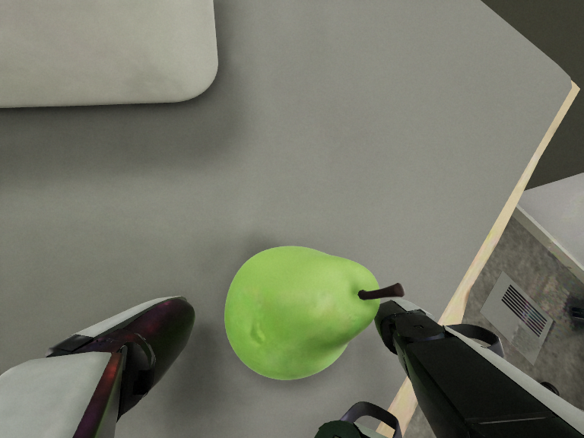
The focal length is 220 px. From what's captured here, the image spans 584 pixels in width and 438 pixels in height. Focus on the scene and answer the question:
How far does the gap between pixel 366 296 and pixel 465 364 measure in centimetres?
3.1

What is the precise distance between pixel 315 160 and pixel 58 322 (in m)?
0.21

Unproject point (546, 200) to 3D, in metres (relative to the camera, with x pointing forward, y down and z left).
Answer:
(1.030, -0.087, -1.192)

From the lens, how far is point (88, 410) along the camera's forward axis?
0.157 feet

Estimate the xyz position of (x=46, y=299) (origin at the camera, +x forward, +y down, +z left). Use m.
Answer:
(0.136, 0.050, 0.152)

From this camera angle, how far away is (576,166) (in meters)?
0.81

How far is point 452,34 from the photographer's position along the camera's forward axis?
259 mm

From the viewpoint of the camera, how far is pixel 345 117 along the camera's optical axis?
0.674 ft

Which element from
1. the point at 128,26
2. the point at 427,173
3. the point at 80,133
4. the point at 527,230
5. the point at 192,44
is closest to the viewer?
the point at 128,26

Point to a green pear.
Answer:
(266,320)

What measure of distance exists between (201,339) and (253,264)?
0.07 meters

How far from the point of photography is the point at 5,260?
5.40 inches

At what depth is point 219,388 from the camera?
0.14 m

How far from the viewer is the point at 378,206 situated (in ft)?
0.62

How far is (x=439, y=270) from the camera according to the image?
7.26 inches

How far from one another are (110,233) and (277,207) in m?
0.12

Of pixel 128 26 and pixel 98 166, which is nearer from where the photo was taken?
pixel 128 26

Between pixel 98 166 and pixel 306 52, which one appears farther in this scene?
pixel 306 52
